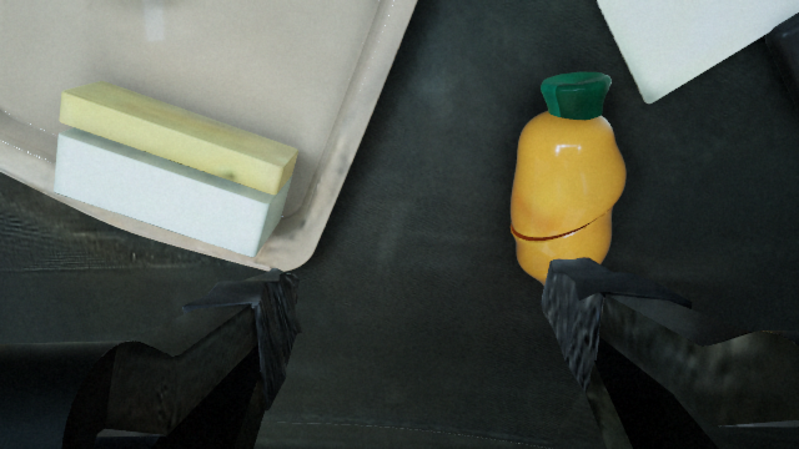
Which way should the end effector shift to line up with the point at <355, 389>, left or right?
left
Tell me the along-axis distance from the gripper's tips to the yellow-orange toy. Answer in mm.
42
whats the distance to the point at <552, 420> from the gripper fingers
Answer in mm.
160
Looking through the gripper camera, what's the vertical distance between the gripper's aim line and the yellow-orange toy, in mm? Use signs: + is down.
-12
